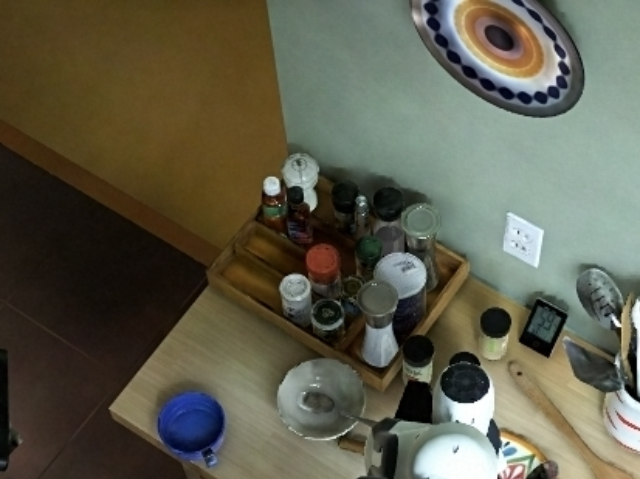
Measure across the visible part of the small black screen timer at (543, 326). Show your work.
Physical size ≈ 5.8 cm
Opposite edges: (528, 320), (560, 334)
Size in pixels = √((560 - 528)² + (334 - 320)²) = 35 px
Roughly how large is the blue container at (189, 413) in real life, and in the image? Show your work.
Physical size ≈ 11.0 cm
Opposite edges: (181, 458), (203, 393)
Size in pixels = √((203 - 181)² + (458 - 393)²) = 69 px
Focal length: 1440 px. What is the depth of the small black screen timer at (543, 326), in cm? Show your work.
Distance from the camera = focal length × physical size / size in pixels = 1440 × 5.8 / 35 = 238.6 cm
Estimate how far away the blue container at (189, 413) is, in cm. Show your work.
Distance from the camera = focal length × physical size / size in pixels = 1440 × 11.0 / 69 = 229.6 cm
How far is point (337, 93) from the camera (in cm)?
227.0
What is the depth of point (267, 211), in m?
2.44
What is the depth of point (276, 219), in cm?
245.6
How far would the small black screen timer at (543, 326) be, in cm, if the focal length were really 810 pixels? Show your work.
Distance from the camera = focal length × physical size / size in pixels = 810 × 5.8 / 35 = 134.2 cm
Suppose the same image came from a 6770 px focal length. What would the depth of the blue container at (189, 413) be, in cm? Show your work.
Distance from the camera = focal length × physical size / size in pixels = 6770 × 11.0 / 69 = 1079.3 cm
